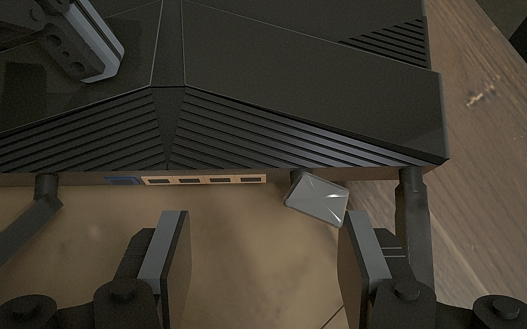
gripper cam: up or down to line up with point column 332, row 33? Up from the camera's view.
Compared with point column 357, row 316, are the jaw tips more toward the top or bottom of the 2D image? The jaw tips are closer to the top edge than point column 357, row 316.
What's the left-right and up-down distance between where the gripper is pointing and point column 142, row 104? Shift it 57 mm to the left and 2 mm up.
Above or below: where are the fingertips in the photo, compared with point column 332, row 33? The fingertips appear below point column 332, row 33 in the photo.
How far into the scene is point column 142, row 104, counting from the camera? Point column 142, row 104 sits about 290 mm away.
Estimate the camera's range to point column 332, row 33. Roughly 309 mm.
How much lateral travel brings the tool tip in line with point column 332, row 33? Just about 34 mm to the right.
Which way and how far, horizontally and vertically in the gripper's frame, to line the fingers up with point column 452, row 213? In gripper coordinates, pointing the fingers straight at point column 452, row 213 calls for a shift of 112 mm to the right and 80 mm down.
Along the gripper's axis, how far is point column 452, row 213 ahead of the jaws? 182 mm from the fingertips.
